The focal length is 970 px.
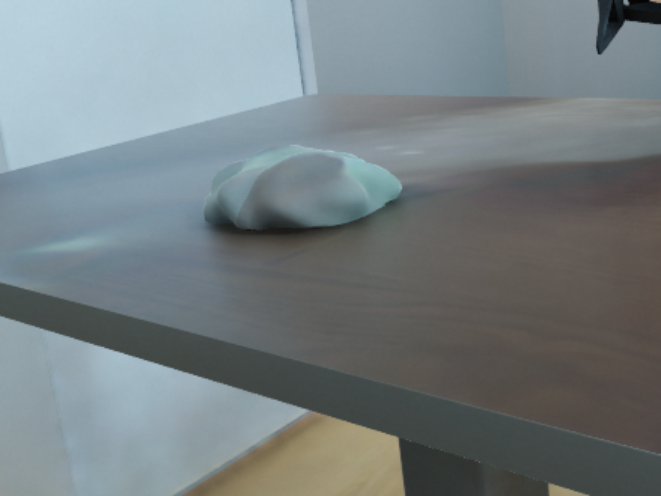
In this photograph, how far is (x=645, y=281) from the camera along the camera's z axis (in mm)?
446

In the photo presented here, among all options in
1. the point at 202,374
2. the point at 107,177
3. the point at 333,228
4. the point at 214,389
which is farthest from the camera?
the point at 214,389

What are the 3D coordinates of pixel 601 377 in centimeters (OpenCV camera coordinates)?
(10.1, 4.8, 35.9)

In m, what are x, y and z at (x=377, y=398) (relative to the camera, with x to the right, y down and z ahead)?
(0.019, 0.059, 0.386)

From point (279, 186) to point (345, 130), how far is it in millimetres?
323

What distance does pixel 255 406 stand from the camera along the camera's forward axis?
1899mm

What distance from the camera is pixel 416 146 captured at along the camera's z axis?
0.81 m

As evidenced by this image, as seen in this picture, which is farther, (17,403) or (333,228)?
(17,403)

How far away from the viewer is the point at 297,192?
60.6 centimetres

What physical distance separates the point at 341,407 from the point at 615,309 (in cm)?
12.7

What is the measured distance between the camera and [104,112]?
1.57 meters

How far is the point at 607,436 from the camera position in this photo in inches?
12.51

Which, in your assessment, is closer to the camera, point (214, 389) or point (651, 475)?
point (651, 475)

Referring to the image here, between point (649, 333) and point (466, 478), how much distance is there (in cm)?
33.7

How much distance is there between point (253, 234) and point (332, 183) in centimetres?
5.8

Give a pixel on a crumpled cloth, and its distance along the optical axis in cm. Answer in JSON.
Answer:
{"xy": [274, 199], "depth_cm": 60.2}

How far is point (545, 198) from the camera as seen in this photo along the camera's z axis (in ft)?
1.98

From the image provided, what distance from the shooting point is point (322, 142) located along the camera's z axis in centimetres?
87.6
